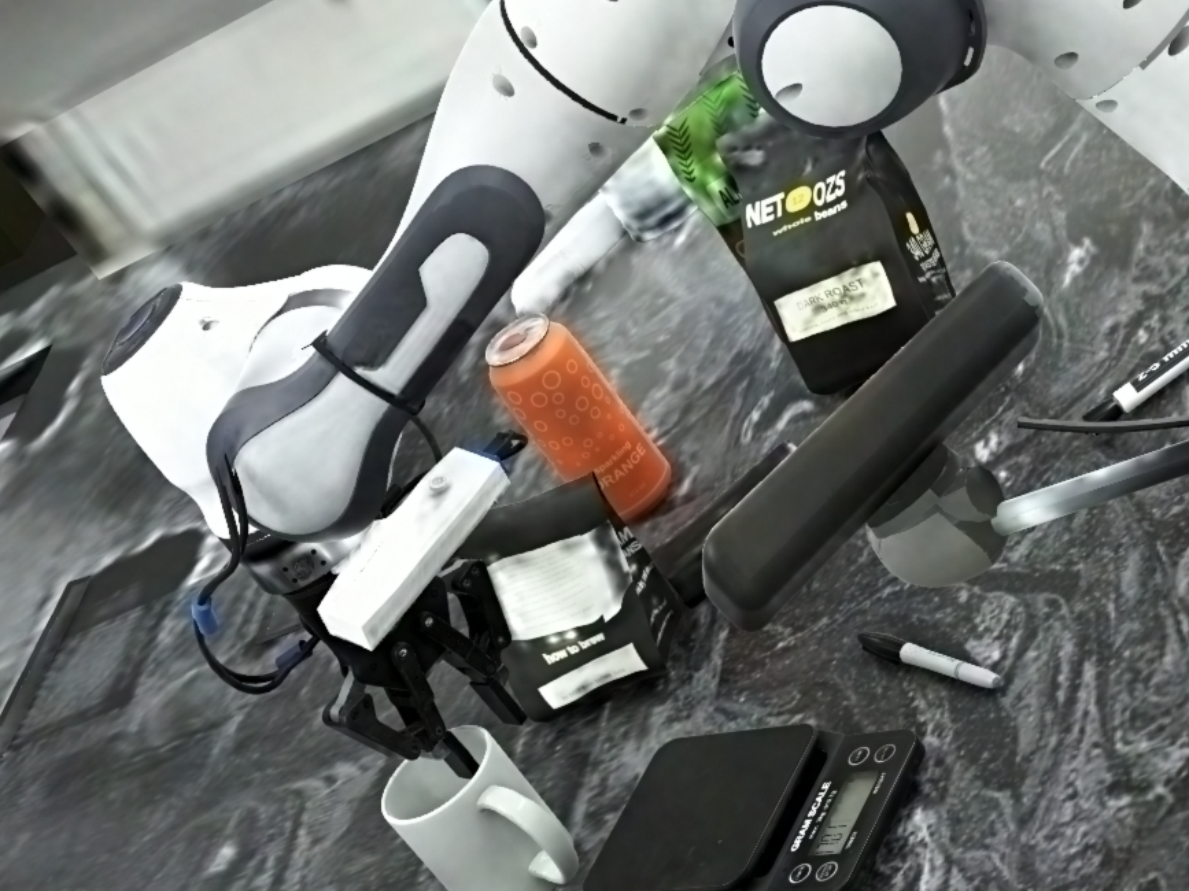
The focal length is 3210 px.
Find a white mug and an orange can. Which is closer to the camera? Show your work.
White mug: pixel (475, 838), depth ~ 193.7 cm
Orange can: pixel (635, 476), depth ~ 225.0 cm
Depths: 193.7 < 225.0
Answer: white mug
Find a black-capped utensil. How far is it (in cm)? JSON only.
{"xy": [882, 649], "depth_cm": 195.0}
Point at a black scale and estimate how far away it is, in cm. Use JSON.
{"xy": [772, 817], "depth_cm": 185.0}
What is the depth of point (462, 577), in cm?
195.1
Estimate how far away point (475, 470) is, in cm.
186.3
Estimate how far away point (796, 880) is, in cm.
181.4
